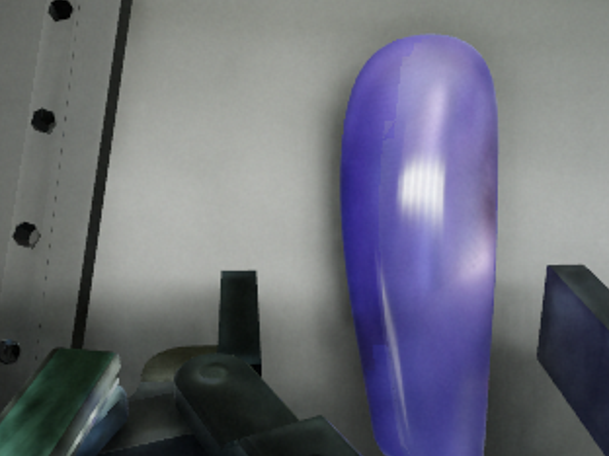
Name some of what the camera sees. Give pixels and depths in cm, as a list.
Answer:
- purple eggplant (430, 174): 16.8 cm

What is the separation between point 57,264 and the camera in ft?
0.58

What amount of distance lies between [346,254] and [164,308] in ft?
0.15

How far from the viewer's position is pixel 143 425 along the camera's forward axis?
0.12 meters

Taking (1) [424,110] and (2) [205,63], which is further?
(2) [205,63]

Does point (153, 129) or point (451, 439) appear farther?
point (153, 129)

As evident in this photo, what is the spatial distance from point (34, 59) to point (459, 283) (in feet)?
0.34

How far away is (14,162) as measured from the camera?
179 mm

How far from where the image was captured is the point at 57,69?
0.596ft

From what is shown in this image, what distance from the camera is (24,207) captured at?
0.584ft

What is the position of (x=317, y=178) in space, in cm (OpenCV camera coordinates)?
(0.3, -1.2, 19.5)

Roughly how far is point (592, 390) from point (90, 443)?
0.09 m

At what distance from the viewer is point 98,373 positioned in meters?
0.11

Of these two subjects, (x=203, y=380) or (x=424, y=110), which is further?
(x=424, y=110)

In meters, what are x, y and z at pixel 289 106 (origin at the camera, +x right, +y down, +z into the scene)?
(-0.004, -0.029, 0.196)

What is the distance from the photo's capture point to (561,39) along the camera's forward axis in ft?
0.66

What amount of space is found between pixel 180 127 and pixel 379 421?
0.263ft

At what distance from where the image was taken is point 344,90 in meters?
0.20
